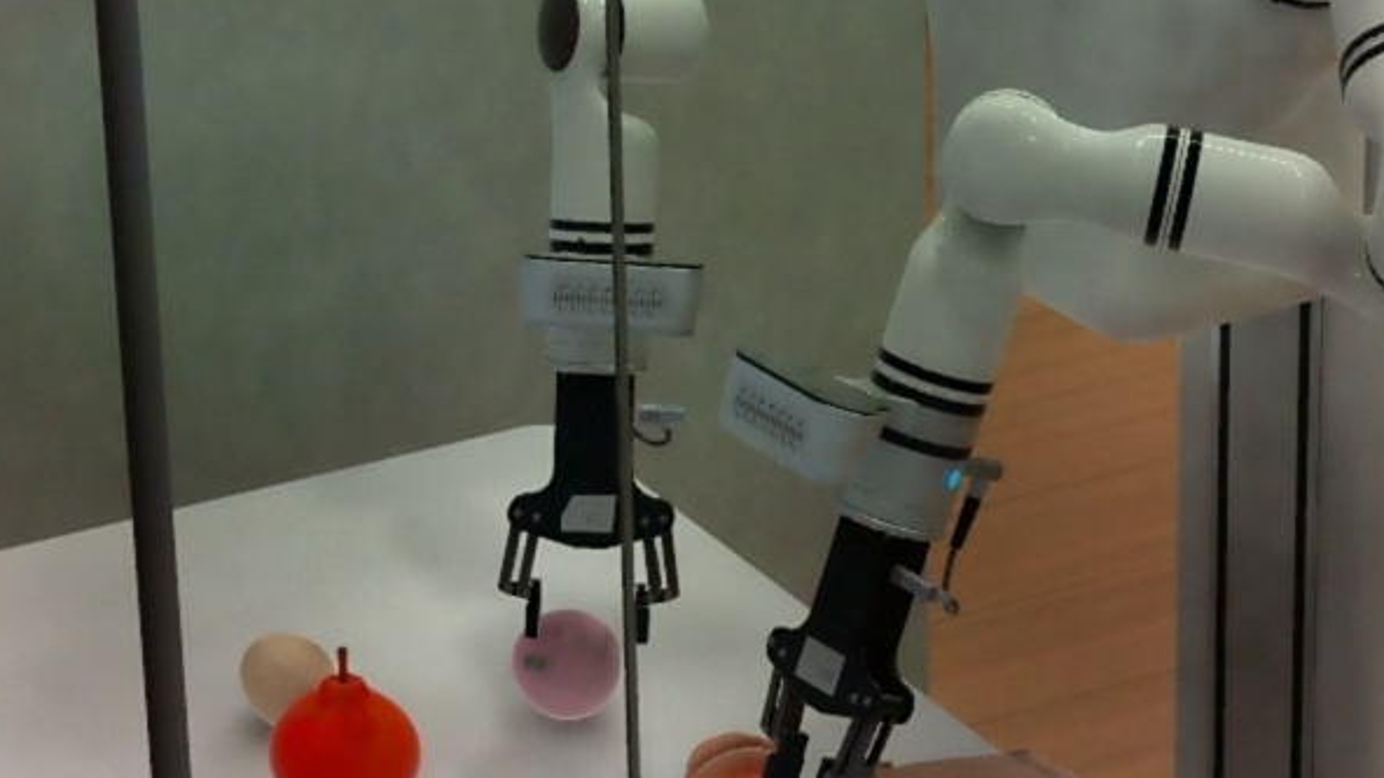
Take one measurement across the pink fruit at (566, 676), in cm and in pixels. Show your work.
Real size ≈ 6.4 cm
Edges: (566, 609), (566, 719)
Size in the image = 719 - 609 = 110 px
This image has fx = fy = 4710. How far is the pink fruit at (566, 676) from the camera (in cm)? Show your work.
Depth = focal length × real size / size in the image = 4710 × 6.4 / 110 = 274.0 cm
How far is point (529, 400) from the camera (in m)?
3.629
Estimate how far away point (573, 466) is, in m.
2.578
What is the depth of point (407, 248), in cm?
353.8
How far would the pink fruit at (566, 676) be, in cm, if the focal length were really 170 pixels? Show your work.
Depth = focal length × real size / size in the image = 170 × 6.4 / 110 = 9.9 cm
